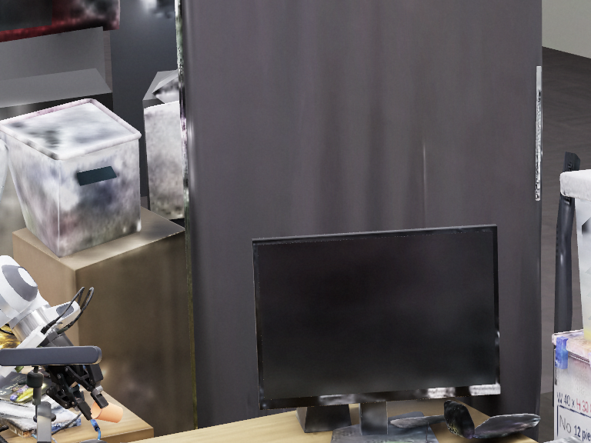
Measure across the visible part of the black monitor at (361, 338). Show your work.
Real size ≈ 49.8 cm
Edge pixels: (256, 345), (499, 331)
Size in the image = √((499 − 256)² + (345 − 331)²) = 243 px
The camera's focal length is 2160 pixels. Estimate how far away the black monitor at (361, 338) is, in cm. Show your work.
Depth = focal length × real size / size in the image = 2160 × 49.8 / 243 = 442.7 cm
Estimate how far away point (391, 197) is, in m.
5.143
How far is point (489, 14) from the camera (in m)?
4.626
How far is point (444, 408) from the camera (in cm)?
454.5
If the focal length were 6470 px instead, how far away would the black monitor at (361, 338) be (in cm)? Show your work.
Depth = focal length × real size / size in the image = 6470 × 49.8 / 243 = 1326.0 cm
